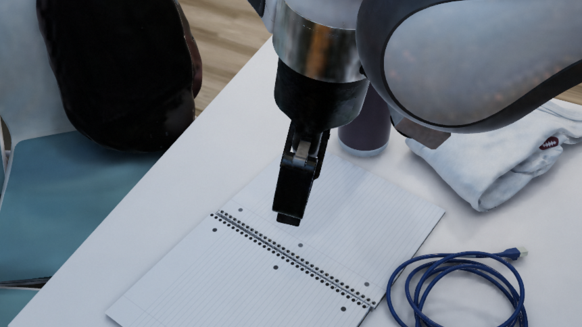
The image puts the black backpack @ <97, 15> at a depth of 1.15 meters.
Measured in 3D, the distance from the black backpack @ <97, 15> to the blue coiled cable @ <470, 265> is 0.85 meters.
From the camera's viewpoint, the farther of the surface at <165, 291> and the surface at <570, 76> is the surface at <165, 291>.
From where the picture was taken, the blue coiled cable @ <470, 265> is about 0.73 meters away.
